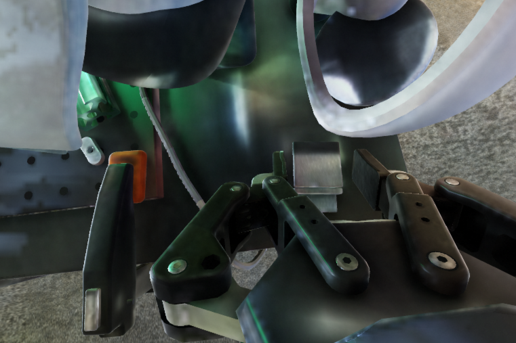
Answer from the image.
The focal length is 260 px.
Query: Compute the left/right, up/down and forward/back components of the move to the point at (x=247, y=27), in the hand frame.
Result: To get to the point at (x=247, y=27): 0.046 m left, 0.082 m up and 0.024 m forward.
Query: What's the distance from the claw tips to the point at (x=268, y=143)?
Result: Something like 0.041 m.
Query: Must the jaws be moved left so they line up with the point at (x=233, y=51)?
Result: Yep.
